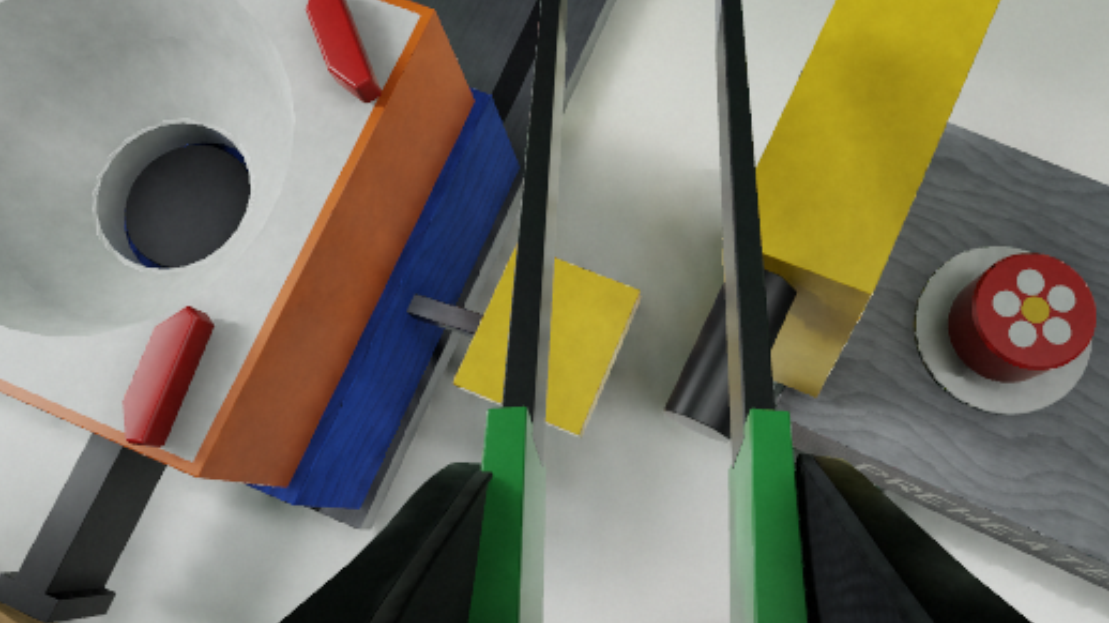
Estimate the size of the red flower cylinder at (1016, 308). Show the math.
True size ≈ 3.5 cm
Opposite edges: (994, 263), (1048, 372)
Size in the image = sqrt((1048 - 994)^2 + (372 - 263)^2) = 122 px
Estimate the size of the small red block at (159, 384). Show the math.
True size ≈ 3.4 cm
Opposite edges: (134, 444), (192, 308)
Size in the image = sqrt((192 - 134)^2 + (444 - 308)^2) = 148 px
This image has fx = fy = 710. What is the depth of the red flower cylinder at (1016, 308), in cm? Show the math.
Distance = focal length * true size / size in the image = 710 * 3.5 / 122 = 20.4 cm
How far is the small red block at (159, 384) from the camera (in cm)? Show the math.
Distance = focal length * true size / size in the image = 710 * 3.4 / 148 = 16.3 cm
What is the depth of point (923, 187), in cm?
24.0
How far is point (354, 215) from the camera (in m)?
0.192
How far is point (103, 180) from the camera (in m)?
0.221
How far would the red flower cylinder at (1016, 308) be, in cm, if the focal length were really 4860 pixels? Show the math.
Distance = focal length * true size / size in the image = 4860 * 3.5 / 122 = 139.4 cm
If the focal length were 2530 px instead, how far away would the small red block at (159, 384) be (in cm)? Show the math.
Distance = focal length * true size / size in the image = 2530 * 3.4 / 148 = 58.1 cm
